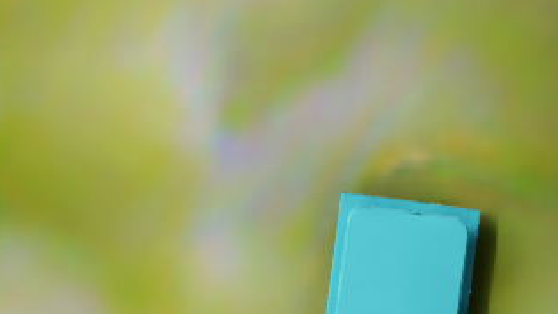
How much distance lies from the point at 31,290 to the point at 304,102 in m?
0.039

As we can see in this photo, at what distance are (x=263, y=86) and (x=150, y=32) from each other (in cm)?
1.5

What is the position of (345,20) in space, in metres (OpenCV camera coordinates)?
(0.008, -0.016, 0.125)

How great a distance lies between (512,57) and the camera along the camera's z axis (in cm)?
12.3

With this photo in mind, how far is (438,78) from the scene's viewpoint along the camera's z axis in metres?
0.124

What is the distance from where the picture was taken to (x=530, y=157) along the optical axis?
0.123 m

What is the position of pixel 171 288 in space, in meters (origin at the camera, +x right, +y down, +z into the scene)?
(-0.012, 0.015, 0.127)

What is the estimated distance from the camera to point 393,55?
12.5 cm

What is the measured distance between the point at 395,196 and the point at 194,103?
0.026 meters

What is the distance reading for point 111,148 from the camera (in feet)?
0.420

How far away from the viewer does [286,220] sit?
4.95 inches

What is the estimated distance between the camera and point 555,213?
12.2cm

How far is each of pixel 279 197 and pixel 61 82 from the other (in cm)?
2.9

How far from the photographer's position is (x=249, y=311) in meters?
0.126

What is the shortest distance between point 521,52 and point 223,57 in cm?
3.4

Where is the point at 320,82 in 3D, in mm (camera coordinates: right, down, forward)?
(5, -9, 125)

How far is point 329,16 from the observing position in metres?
0.125
